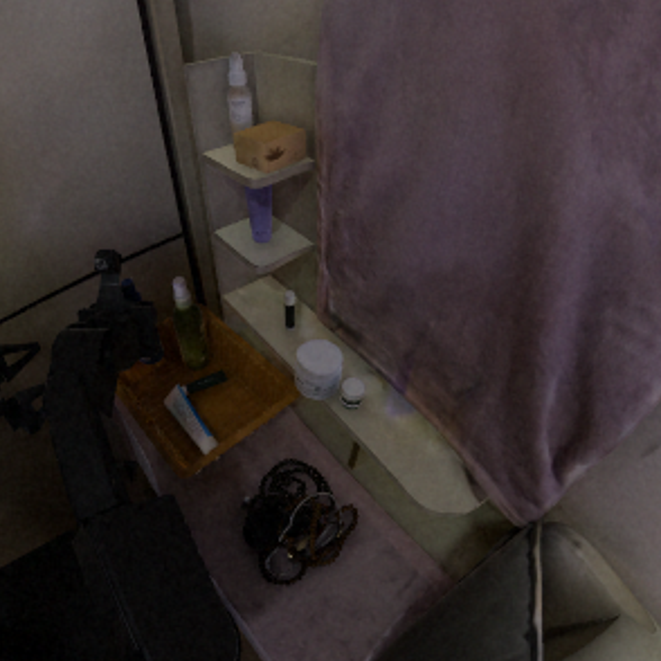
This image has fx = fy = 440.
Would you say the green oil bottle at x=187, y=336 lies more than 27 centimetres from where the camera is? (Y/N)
Y
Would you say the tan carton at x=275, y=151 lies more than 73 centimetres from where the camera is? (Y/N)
N
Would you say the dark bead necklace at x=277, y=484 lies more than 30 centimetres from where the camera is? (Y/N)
Y
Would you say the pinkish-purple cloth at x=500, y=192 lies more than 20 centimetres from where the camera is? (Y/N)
Y
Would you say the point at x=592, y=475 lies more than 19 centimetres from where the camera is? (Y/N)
Y
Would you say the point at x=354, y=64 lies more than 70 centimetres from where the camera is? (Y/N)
N
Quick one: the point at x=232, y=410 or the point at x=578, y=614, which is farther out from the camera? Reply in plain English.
The point at x=232, y=410, I'd say.
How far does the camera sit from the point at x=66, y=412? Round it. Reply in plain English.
35 centimetres or so.
